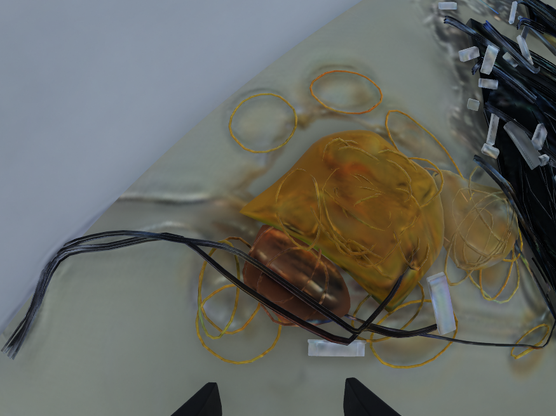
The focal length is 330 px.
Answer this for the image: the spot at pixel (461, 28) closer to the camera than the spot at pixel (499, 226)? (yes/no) no
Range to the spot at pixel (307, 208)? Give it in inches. 6.3 inches
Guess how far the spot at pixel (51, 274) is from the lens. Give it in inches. 6.5 inches
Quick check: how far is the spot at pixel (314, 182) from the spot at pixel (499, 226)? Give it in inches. 4.4 inches
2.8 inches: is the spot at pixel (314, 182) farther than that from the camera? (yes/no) yes
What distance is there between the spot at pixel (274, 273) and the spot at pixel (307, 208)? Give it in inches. 1.4 inches
